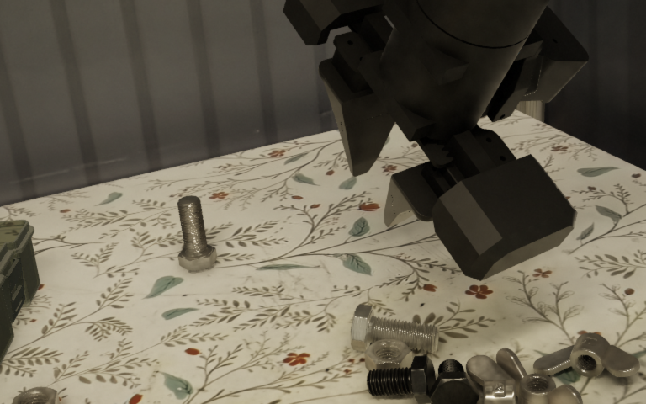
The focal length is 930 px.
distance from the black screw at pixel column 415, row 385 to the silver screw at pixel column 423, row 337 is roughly five centimetres
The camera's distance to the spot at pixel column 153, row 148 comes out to eighty-five centimetres.
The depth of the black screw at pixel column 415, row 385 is forty-eight centimetres.
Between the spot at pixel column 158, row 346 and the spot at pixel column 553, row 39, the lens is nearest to the spot at pixel column 553, row 39.
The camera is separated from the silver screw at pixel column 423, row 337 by fifty-two centimetres.
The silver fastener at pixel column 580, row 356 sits fifty centimetres from the camera.
